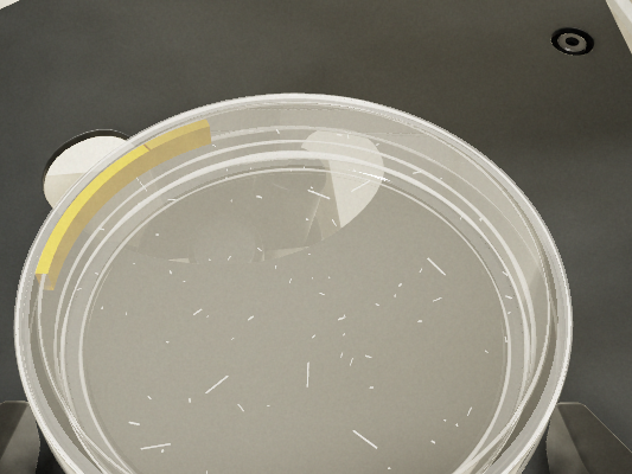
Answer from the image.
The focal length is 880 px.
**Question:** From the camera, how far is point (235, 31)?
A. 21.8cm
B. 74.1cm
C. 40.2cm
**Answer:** A

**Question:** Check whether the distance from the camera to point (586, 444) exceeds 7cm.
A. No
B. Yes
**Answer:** B

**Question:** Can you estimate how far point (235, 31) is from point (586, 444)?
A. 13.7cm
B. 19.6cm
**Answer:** A

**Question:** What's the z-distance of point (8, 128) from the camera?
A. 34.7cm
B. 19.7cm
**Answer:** B

